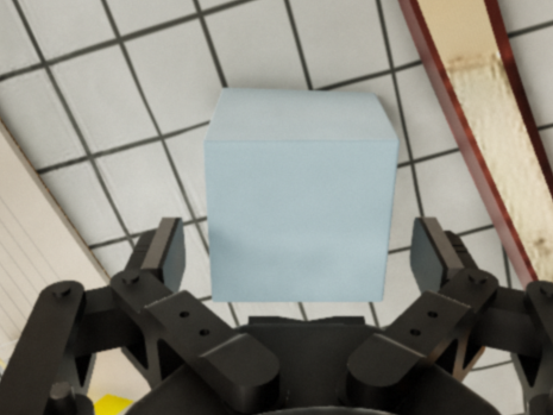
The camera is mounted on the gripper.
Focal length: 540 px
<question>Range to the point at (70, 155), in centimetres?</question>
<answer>Looks like 26.8cm.</answer>
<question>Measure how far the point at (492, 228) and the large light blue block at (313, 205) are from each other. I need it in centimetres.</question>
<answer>Close to 13.0cm.</answer>
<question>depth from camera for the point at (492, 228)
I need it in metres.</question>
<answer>0.282m, roughly.</answer>
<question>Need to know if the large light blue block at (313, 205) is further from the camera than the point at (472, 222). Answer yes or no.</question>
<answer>no</answer>
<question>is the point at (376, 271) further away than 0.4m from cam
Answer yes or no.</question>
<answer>no</answer>
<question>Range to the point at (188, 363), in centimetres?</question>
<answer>Looks like 12.5cm.</answer>
